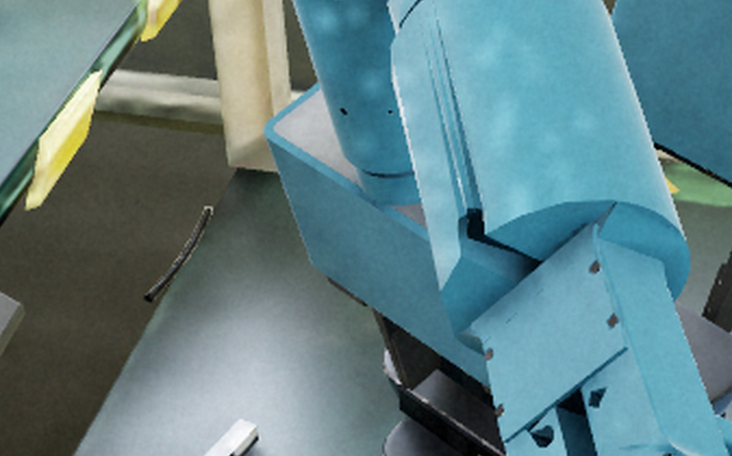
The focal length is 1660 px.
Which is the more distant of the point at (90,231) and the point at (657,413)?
the point at (90,231)
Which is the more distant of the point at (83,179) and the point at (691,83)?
the point at (83,179)
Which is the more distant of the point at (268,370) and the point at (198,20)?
the point at (198,20)
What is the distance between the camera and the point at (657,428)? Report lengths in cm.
about 37.8cm
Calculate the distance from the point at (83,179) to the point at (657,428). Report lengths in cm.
about 224.3cm
